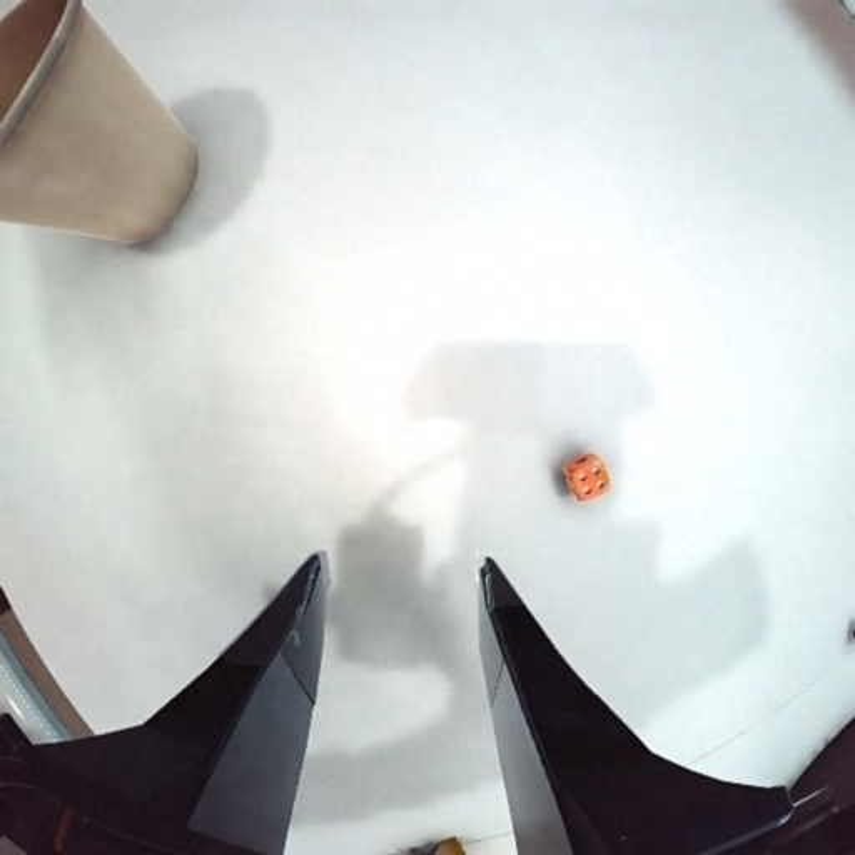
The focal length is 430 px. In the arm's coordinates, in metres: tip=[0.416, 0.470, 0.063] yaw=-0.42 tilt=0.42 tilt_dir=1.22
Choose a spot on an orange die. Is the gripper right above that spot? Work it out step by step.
Orange die: at (583, 480)
Spot straight below the gripper: (414, 517)
Offset right in the picture ≈ 0.055 m
Offset up in the picture ≈ 0.015 m
Picture right, in the arm's axes = (cos(yaw), sin(yaw)) = (cos(-0.42), sin(-0.42)) = (0.913, -0.408)
Picture up, in the arm's axes = (-sin(yaw), cos(yaw)) = (0.408, 0.913)
Move = offset right × picture right + offset up × picture up = 0.055 × (0.913, -0.408) + 0.015 × (0.408, 0.913) = (0.056, -0.009) m
Target = tip + move = (0.416, 0.470) + (0.056, -0.009) = (0.472, 0.461) m
Length of the move = √(0.056² + (-0.009)²) = 0.057 m
Lined up (within 0.02 m)? 0.057 ≥ 0.02, so no
